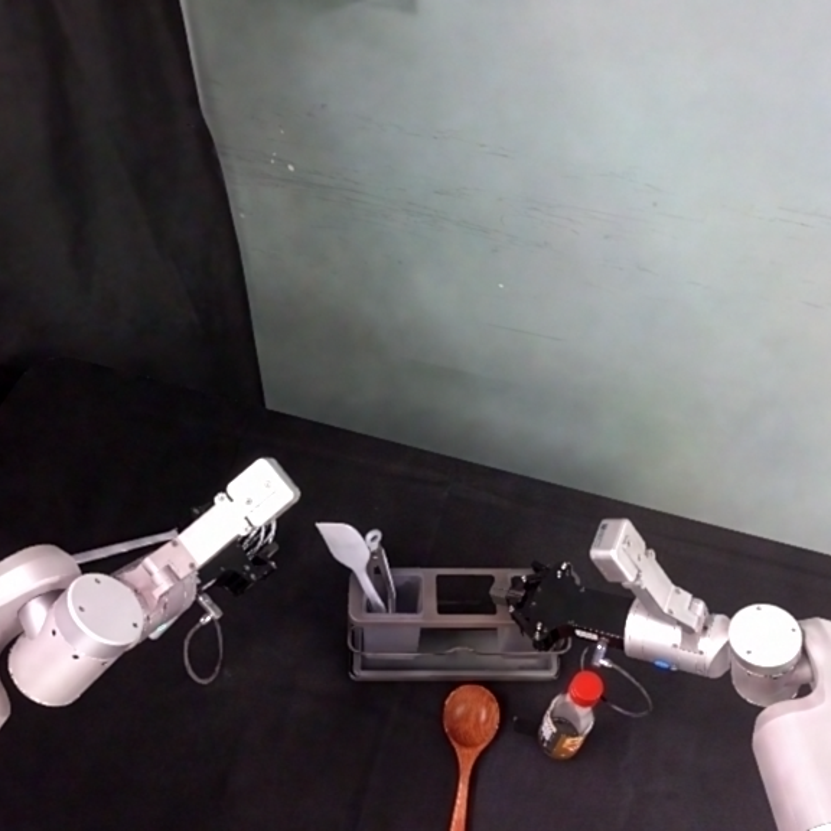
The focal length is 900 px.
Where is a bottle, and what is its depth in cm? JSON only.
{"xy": [561, 736], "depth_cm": 92.7}
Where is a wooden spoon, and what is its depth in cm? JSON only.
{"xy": [478, 709], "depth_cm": 101.0}
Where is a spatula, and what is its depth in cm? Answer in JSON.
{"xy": [358, 557], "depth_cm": 87.7}
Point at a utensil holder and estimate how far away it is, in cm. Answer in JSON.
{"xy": [430, 621], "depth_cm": 90.4}
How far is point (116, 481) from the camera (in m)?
1.16
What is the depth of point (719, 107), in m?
1.03
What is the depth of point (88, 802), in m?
0.94
